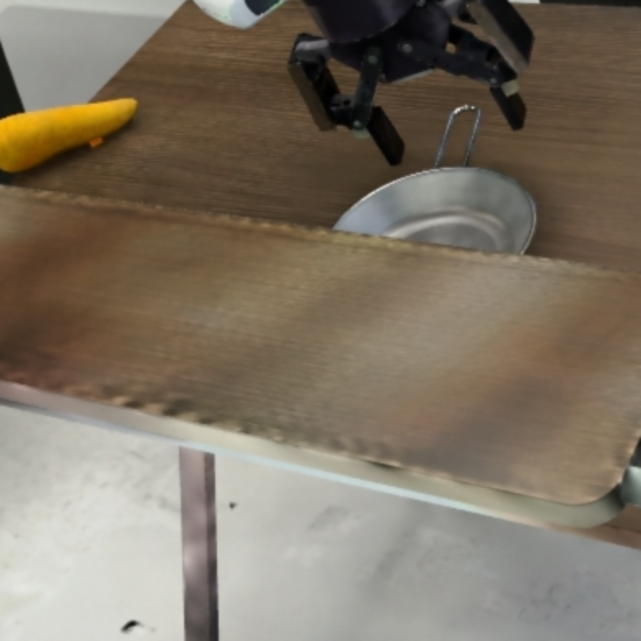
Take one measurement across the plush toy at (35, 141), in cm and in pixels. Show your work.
Physical span ≈ 4.0 cm
Opposite edges: (25, 113), (43, 162)
Span in pixels = √((43 - 25)² + (162 - 113)²) = 52 px
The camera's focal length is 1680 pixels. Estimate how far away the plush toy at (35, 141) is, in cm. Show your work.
Distance from the camera = focal length · physical span / span in pixels = 1680 · 4.0 / 52 = 129.2 cm
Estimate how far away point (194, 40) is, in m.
1.351
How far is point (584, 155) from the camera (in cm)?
108.6
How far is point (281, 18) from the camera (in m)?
1.339
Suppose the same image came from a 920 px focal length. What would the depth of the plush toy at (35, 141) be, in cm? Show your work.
Distance from the camera = focal length · physical span / span in pixels = 920 · 4.0 / 52 = 70.8 cm
